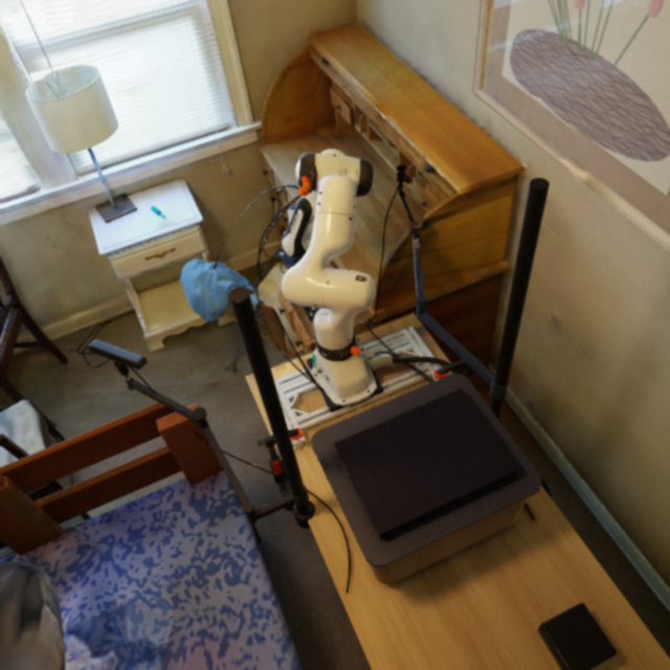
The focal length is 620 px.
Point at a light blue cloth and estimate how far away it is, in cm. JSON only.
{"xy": [215, 292], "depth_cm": 230.9}
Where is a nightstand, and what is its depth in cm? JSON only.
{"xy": [150, 255], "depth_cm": 280.1}
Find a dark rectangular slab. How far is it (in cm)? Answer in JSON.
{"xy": [432, 448], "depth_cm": 148.3}
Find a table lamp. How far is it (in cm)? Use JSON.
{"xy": [65, 117], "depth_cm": 239.2}
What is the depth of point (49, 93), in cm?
249.3
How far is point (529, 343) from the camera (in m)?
2.45
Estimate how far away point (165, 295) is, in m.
3.27
